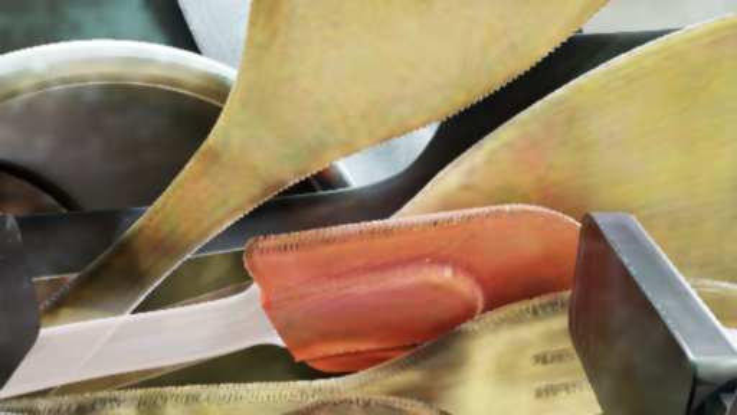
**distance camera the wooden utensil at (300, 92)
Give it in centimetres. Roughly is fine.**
14 cm

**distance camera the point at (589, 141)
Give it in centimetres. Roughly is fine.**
15 cm

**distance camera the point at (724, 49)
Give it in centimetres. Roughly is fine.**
13 cm

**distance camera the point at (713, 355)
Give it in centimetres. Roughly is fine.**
6 cm

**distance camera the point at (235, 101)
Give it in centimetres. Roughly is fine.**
14 cm

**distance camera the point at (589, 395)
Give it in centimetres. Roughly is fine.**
17 cm

